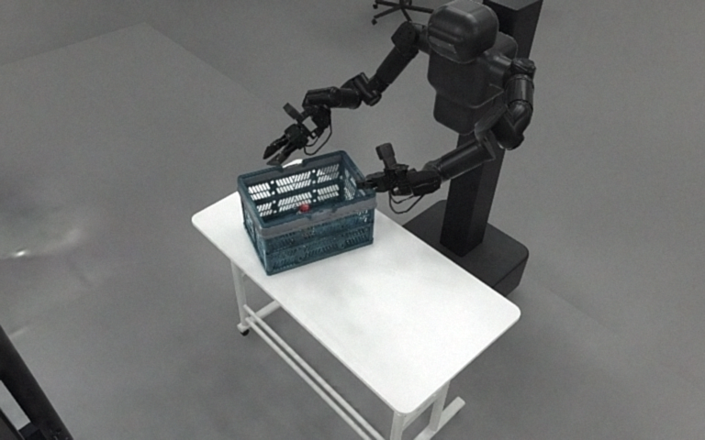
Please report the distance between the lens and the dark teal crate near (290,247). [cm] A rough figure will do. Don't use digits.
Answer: two hundred three centimetres
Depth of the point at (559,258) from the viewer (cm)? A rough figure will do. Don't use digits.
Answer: three hundred twenty-five centimetres
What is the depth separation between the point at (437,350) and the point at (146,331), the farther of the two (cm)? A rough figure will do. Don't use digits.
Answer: ninety-six centimetres
